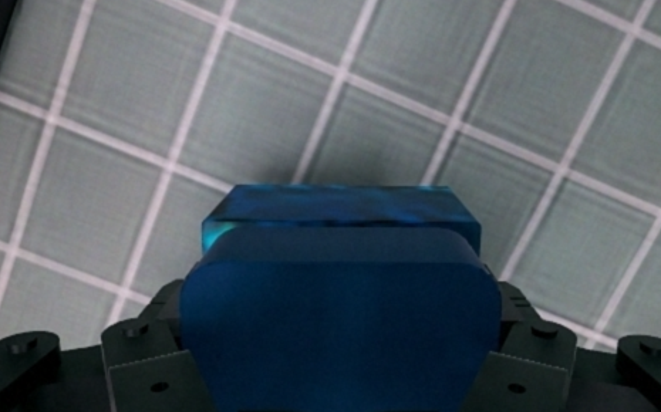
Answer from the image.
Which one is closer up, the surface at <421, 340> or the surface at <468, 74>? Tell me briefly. the surface at <421, 340>
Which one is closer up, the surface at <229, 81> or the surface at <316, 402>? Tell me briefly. the surface at <316, 402>
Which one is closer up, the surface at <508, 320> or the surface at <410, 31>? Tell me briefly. the surface at <508, 320>
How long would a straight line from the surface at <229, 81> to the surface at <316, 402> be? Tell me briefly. Around 4.0 in, point to point.
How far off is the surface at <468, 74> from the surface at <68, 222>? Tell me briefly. Looks like 5.4 in.
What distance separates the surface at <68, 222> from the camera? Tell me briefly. About 7.3 in.
